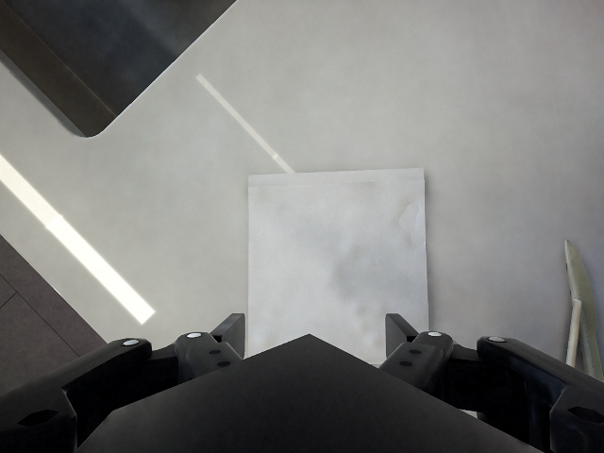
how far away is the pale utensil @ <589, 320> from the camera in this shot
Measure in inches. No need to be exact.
9
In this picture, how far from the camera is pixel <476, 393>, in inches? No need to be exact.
4
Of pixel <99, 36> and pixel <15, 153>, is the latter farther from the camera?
no
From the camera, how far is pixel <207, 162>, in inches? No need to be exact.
9
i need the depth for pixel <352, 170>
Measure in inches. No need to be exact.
9
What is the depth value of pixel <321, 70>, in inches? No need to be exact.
9
